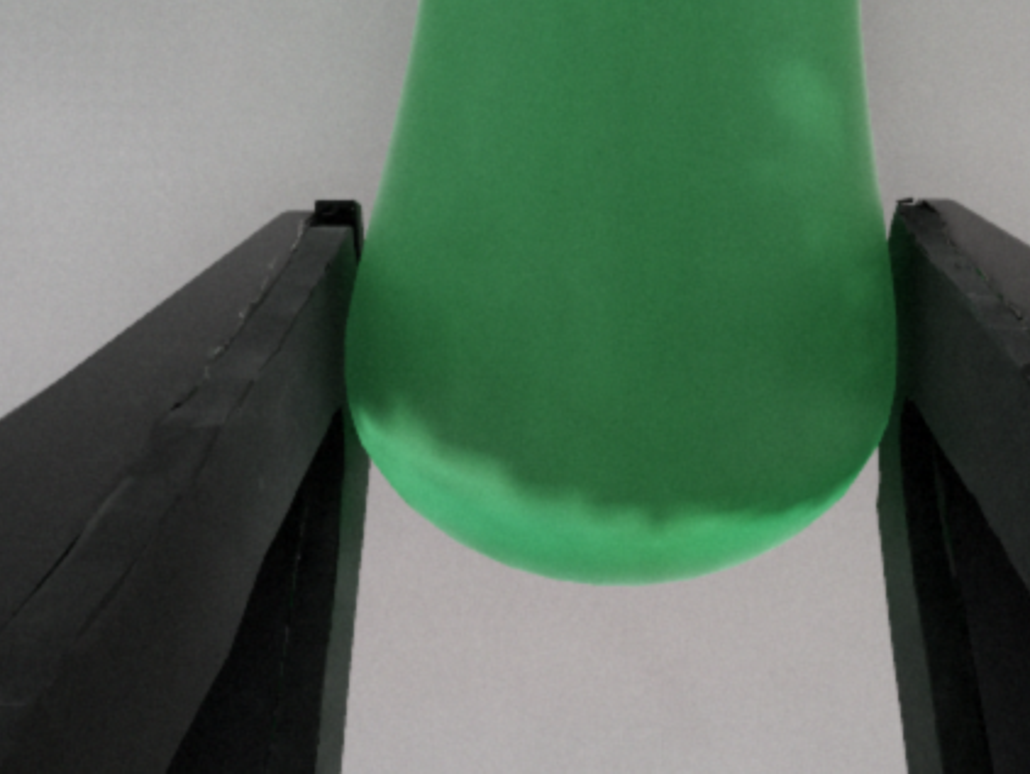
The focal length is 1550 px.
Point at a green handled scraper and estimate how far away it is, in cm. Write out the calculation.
Location: (699, 133)
Opposite edges: (400, 94), (868, 94)
Size in the image = 868 - 400 = 468 px
True size ≈ 2.6 cm
Distance = focal length × true size / size in the image = 1550 × 2.6 / 468 = 8.6 cm
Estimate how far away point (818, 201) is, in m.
0.086
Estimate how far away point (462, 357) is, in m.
0.085
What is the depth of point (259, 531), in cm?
7.1
